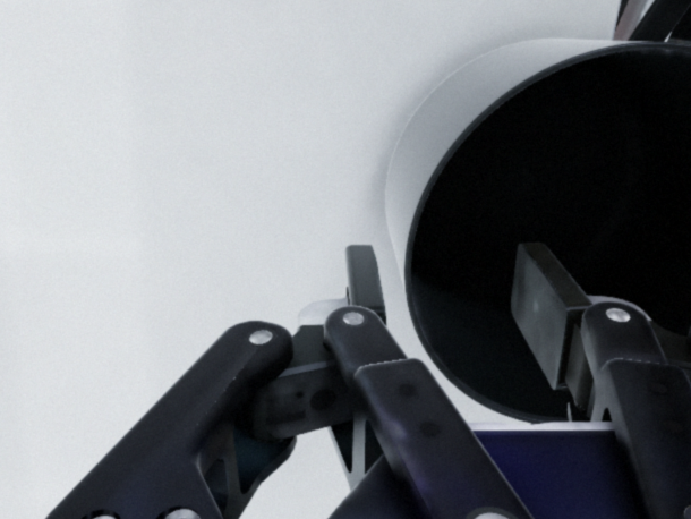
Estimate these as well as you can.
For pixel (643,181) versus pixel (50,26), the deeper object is pixel (643,181).
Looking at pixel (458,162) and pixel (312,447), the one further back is pixel (312,447).
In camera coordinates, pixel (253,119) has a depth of twenty-five centimetres.
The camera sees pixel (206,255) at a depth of twenty-seven centimetres.
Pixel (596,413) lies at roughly eleven centimetres from the camera.
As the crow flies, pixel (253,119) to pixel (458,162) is nine centimetres.
